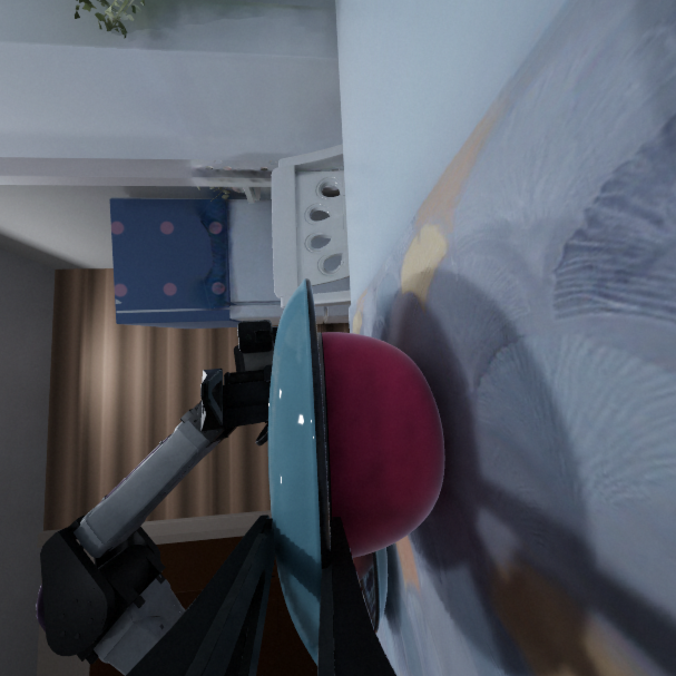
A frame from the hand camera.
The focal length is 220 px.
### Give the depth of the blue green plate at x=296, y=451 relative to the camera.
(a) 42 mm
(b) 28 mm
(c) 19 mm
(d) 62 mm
d

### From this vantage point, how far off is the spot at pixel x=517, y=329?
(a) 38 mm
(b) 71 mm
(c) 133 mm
b

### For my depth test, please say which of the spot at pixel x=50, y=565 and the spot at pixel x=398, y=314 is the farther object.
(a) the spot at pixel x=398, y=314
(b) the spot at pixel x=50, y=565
b

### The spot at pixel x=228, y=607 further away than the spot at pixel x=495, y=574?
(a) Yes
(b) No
b

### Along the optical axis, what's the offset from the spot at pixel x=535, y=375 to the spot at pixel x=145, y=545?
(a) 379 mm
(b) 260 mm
b

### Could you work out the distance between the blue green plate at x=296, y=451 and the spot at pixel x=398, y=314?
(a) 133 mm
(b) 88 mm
a

